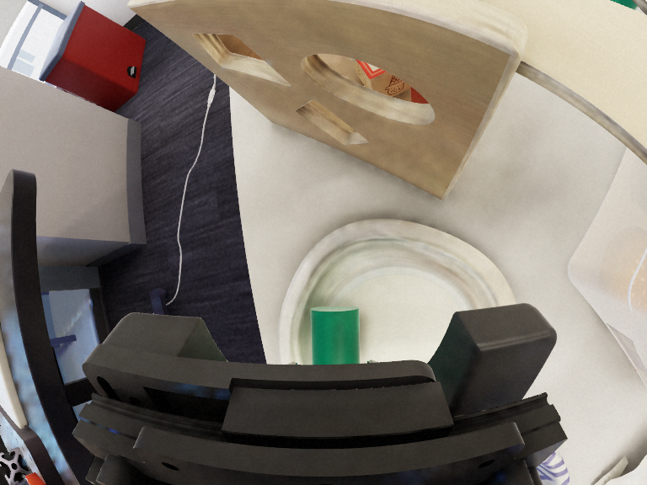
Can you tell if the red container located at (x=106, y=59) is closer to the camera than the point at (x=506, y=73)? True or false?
false
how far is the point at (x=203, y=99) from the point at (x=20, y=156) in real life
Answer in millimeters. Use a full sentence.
A straight line from the point at (x=20, y=156) to the point at (x=203, y=99) would be 875 millimeters long.
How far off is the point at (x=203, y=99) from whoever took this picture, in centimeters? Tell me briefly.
The point at (x=203, y=99) is at a depth of 117.8 centimeters.
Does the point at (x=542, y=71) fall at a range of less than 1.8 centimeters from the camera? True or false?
false
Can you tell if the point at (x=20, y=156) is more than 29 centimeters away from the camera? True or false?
true
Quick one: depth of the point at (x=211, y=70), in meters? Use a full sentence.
The camera is separated from the point at (x=211, y=70) by 0.128 meters.
